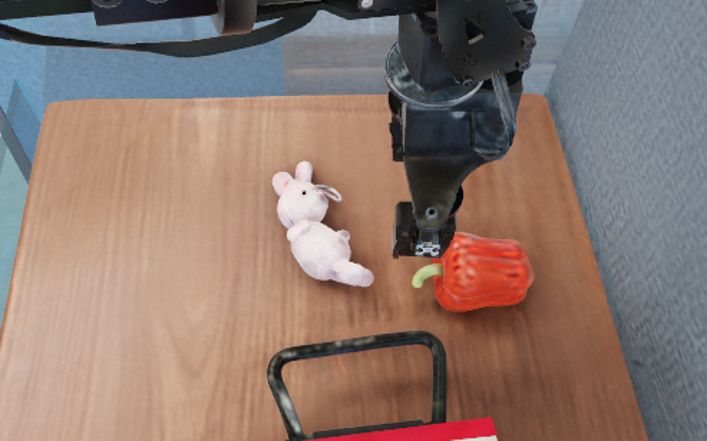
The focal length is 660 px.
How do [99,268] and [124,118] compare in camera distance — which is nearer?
[99,268]

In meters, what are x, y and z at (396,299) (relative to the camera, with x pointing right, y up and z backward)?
(0.029, -0.053, -0.442)

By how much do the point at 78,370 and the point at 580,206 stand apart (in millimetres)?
360

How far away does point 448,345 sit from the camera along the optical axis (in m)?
0.427

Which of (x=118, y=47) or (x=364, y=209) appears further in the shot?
(x=364, y=209)

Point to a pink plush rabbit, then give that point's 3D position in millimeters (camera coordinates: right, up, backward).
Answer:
(311,249), at (-27, -19, -426)

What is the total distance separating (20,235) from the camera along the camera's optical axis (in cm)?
45.6

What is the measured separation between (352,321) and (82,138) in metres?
0.248

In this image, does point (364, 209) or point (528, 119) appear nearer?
point (364, 209)

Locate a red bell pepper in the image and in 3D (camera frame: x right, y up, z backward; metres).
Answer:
(491, 271), at (0.086, -0.032, -0.409)

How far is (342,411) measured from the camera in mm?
403

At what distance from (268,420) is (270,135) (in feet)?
0.704

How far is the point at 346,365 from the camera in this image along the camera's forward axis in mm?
418

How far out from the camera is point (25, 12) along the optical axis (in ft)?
0.598

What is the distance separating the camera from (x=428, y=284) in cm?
44.9

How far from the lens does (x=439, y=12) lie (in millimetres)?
215

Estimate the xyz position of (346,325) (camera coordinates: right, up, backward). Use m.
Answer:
(-0.005, -0.069, -0.431)

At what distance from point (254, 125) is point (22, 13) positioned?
0.329 meters

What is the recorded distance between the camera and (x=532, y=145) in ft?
1.682
